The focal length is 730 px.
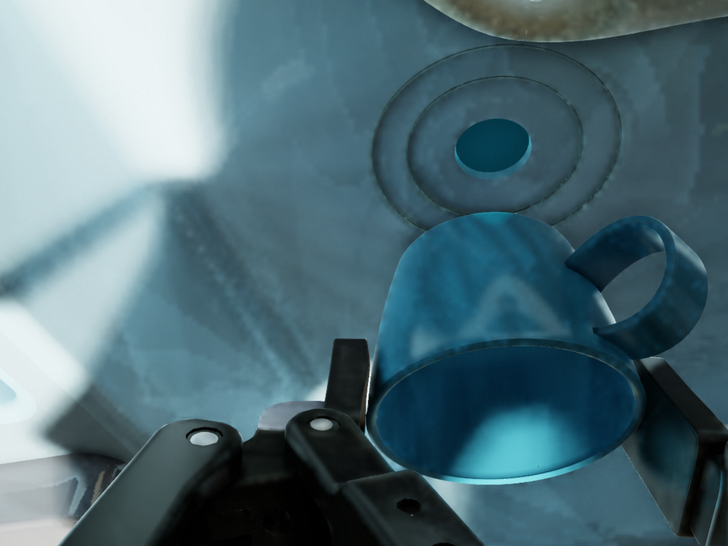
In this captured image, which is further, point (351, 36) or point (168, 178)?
point (168, 178)

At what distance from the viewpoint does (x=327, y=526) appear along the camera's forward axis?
4.70 inches

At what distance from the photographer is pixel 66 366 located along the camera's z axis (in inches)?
5.55

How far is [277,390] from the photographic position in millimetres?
230

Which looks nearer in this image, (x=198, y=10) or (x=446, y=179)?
(x=198, y=10)

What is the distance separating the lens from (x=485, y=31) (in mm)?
130

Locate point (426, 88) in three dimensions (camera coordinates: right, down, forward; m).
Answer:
(0.014, -0.041, 0.164)

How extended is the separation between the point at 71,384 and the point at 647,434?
0.385 feet

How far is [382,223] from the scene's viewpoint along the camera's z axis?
7.59 inches

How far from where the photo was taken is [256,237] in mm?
196

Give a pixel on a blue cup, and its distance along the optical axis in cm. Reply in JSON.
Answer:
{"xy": [517, 406], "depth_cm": 18.4}

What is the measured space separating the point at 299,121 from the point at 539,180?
2.44 inches

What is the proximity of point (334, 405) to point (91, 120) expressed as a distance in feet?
0.268

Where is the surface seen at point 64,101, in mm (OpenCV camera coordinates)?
(-61, -35, 150)

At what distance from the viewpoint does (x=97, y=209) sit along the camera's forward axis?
156mm

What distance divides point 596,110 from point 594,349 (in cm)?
6.2

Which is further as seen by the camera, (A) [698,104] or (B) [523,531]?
(B) [523,531]

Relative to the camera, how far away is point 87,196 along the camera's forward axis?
0.153 m
